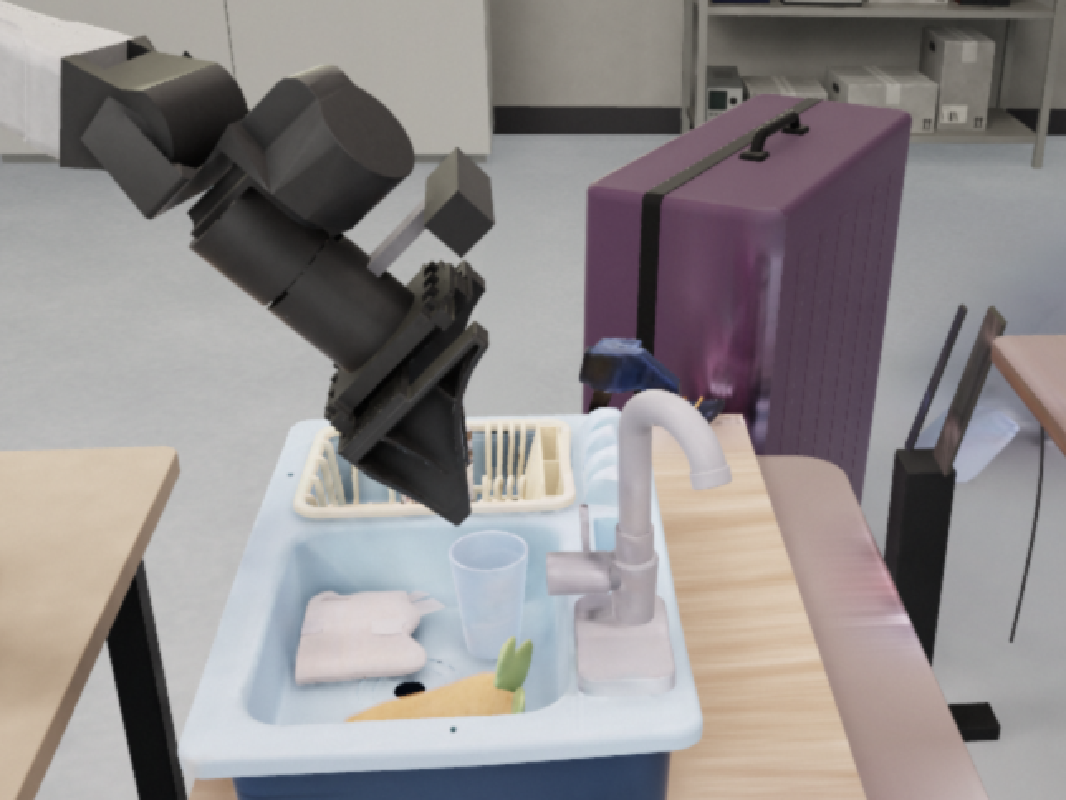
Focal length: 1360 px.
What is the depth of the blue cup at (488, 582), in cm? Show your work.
Real span ~ 7.9 cm
Edges: (488, 532), (488, 658)
Apparent span = 658 - 532 = 126 px
Distance = focal length * real span / apparent span = 1360 * 7.9 / 126 = 85.3 cm
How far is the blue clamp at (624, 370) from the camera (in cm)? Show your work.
Real span ~ 7.6 cm
Edges: (579, 378), (663, 365)
Apparent span = sqrt((663 - 579)**2 + (378 - 365)**2) = 85 px
Distance = focal length * real span / apparent span = 1360 * 7.6 / 85 = 121.6 cm
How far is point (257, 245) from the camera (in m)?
0.689
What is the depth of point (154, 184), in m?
0.672
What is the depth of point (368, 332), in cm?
71.9
